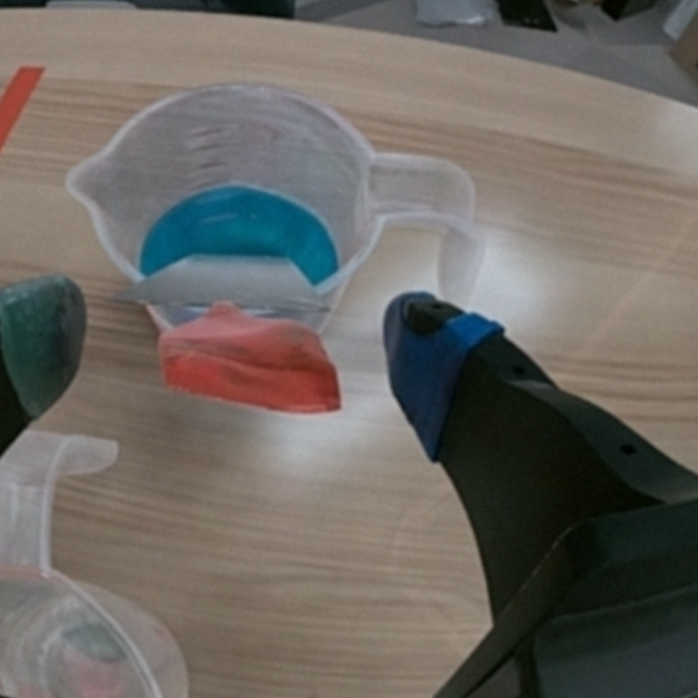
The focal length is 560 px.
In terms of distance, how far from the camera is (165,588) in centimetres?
20.2

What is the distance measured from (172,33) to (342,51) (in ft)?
0.36

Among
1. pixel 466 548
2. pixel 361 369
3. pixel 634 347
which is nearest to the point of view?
pixel 466 548

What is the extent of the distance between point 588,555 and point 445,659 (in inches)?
7.69

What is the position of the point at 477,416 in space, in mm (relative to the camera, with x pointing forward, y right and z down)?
(93, 22, 12)

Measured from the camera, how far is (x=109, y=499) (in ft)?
0.69

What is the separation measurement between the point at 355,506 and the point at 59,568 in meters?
0.12

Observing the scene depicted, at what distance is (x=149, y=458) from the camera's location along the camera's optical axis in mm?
218

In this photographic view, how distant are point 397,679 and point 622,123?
341mm

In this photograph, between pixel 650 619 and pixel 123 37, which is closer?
pixel 650 619

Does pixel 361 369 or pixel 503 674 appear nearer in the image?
pixel 503 674

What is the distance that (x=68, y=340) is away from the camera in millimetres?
106

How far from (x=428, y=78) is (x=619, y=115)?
13.5 centimetres

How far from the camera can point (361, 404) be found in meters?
0.24

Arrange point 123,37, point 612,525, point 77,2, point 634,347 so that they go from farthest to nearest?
point 77,2 > point 123,37 > point 634,347 > point 612,525

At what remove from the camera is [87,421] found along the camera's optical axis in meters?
0.22

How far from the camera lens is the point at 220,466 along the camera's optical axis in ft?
0.73

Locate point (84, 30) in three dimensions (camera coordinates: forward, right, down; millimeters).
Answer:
(295, -172, -204)

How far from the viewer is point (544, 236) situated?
281 millimetres

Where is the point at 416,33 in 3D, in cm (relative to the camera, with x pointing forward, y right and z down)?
(136.8, 20.3, -85.3)

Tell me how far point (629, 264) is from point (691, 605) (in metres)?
0.27

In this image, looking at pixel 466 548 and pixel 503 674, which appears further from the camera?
pixel 466 548

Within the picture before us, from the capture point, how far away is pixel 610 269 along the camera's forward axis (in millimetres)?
280
